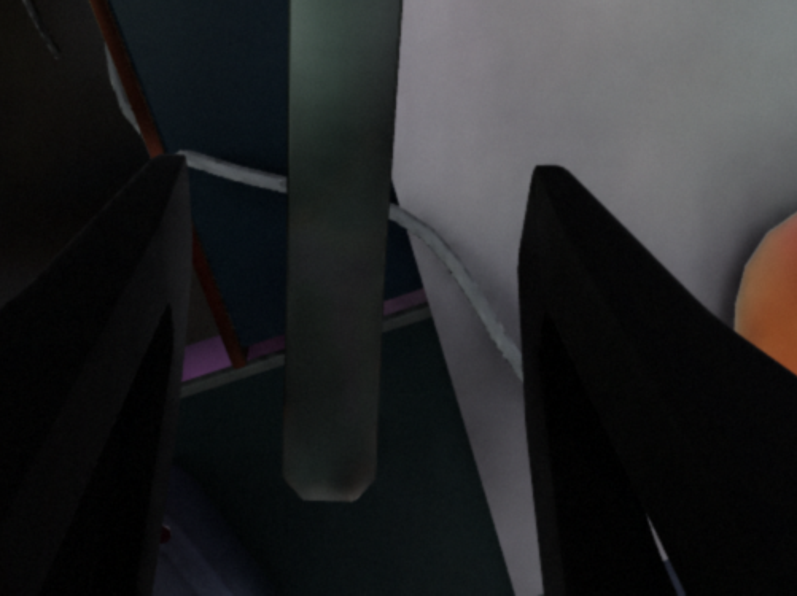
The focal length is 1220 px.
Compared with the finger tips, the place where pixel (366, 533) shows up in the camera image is lower.
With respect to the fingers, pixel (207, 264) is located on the left.
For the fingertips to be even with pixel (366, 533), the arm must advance 6.2 cm.
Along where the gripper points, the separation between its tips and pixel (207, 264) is 8.6 cm.
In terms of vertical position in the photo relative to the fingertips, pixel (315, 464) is further down.
